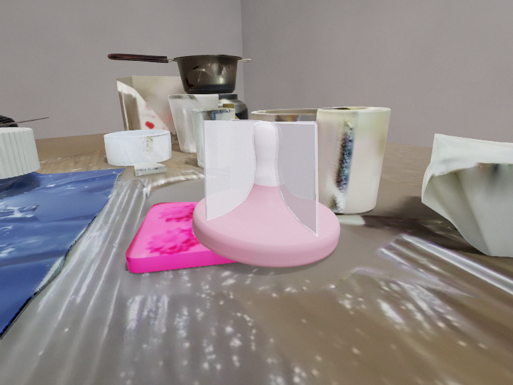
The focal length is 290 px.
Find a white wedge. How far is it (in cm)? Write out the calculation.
Location: (144, 168)
Edges: (135, 169), (166, 166)
Span in pixels = sqrt((166 - 135)^2 + (169 - 166)^2) = 31 px
Real span ≈ 3.5 cm
Distance = focal length * real span / span in pixels = 290 * 3.5 / 31 = 32.7 cm
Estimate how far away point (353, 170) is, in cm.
20.7
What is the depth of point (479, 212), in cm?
15.3
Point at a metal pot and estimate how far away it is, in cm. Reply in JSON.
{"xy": [200, 71], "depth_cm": 54.2}
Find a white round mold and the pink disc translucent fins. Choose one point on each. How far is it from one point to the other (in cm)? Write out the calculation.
White round mold: pixel (119, 146), depth ≈ 38.6 cm
Pink disc translucent fins: pixel (238, 222), depth ≈ 15.7 cm
Difference across the image ≈ 19.0 cm
Depth difference = 38.6 - 15.7 = 22.9 cm
Straight-line distance = sqrt(difference across the image^2 + depth difference^2) = sqrt(19.0^2 + 22.9^2) = 29.8 cm
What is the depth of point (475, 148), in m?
0.159
